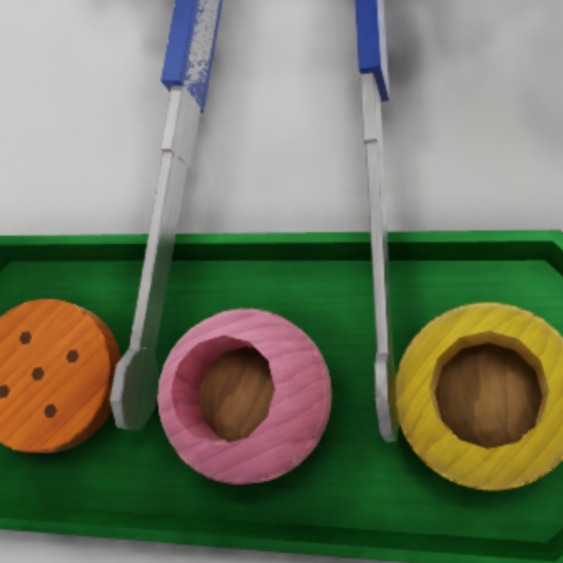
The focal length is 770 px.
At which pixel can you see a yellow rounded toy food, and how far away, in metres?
[471,385], 0.148 metres

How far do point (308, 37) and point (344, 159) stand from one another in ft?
0.115

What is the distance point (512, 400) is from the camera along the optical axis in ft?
0.477

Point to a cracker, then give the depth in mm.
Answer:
(17, 400), 182 mm

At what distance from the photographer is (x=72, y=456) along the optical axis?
18.3cm

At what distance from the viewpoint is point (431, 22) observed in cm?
18.9

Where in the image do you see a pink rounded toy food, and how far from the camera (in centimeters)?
(269, 418), 14.5 centimeters

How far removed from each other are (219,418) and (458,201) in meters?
0.074

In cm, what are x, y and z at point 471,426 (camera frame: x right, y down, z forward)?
(3.7, 2.8, 14.6)

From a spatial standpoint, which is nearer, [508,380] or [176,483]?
[508,380]

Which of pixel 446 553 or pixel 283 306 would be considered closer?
pixel 446 553

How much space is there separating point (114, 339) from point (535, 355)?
3.91 inches

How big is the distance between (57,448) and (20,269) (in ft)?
0.157

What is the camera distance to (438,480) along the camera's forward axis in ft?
0.528

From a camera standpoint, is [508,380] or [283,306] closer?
[508,380]

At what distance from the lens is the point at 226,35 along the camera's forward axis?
7.99 inches

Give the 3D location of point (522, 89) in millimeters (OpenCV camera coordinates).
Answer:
(57, -45, 180)

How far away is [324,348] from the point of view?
0.173 m

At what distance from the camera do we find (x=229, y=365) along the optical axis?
0.162 meters

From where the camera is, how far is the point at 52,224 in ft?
0.669
